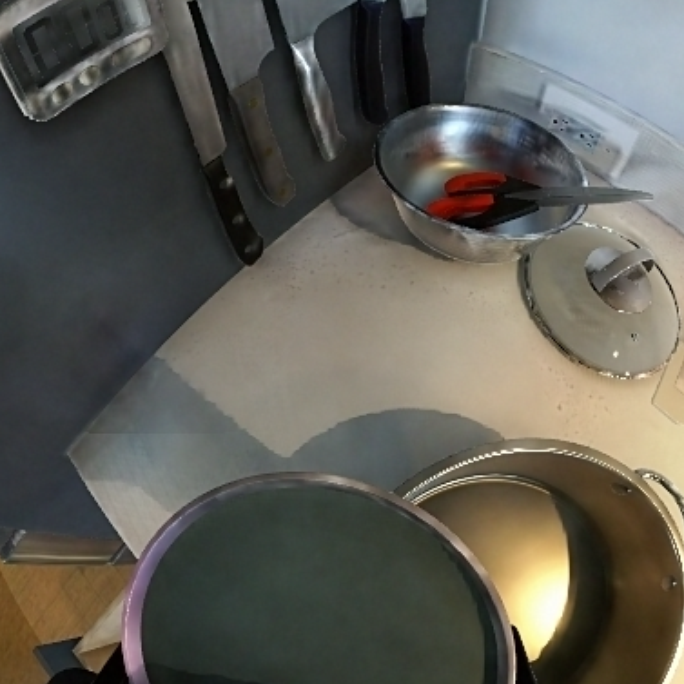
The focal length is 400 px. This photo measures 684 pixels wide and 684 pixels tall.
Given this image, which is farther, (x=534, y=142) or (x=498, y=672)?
(x=534, y=142)

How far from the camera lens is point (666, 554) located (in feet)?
0.505

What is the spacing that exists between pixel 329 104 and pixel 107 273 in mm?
210

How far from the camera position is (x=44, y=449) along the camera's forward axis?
27.5cm

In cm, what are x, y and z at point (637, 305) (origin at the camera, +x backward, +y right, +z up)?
(-27.7, 25.6, 3.4)

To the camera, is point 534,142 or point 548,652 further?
point 534,142

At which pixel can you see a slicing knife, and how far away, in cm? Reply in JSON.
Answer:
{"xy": [205, 129], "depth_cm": 22.3}

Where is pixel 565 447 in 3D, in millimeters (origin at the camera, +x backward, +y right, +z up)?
(-184, 119, -57)

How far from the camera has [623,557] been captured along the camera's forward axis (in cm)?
20.0

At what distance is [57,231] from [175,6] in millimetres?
147

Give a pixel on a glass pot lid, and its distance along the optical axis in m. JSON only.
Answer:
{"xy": [572, 298], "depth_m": 0.297}

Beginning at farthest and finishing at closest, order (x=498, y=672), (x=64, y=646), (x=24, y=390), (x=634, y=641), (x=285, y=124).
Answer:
(x=64, y=646)
(x=285, y=124)
(x=24, y=390)
(x=634, y=641)
(x=498, y=672)

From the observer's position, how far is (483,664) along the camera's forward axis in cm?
5.0

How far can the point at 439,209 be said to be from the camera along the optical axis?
35.8cm

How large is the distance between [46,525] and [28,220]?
323mm

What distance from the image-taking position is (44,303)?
0.715 feet

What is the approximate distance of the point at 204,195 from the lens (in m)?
0.278

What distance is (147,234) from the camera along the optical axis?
0.260m

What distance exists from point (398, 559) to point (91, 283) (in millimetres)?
273
